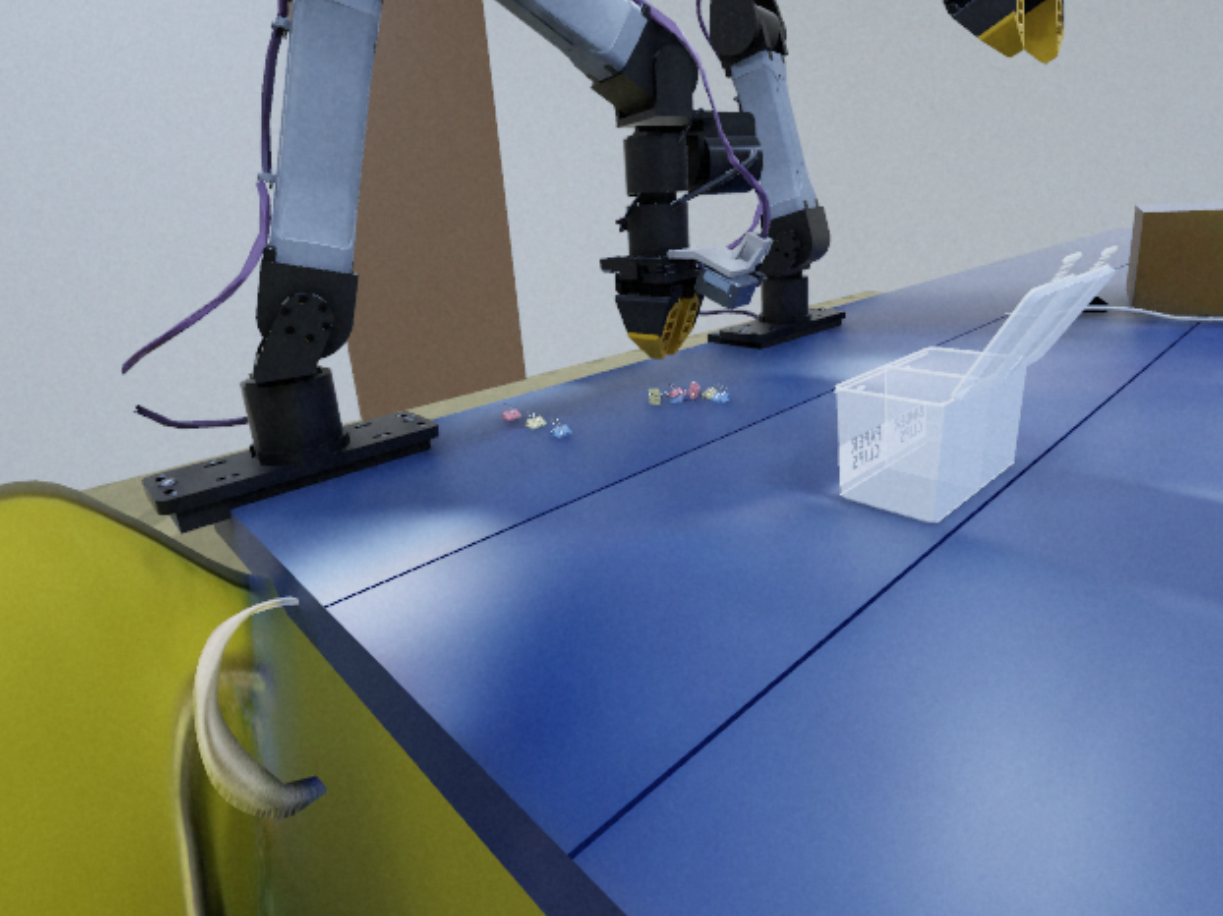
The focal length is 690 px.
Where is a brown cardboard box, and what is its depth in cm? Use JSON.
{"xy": [1210, 278], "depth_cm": 86.2}
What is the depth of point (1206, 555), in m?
0.341
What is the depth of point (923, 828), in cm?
20.7
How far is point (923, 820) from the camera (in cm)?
21.0
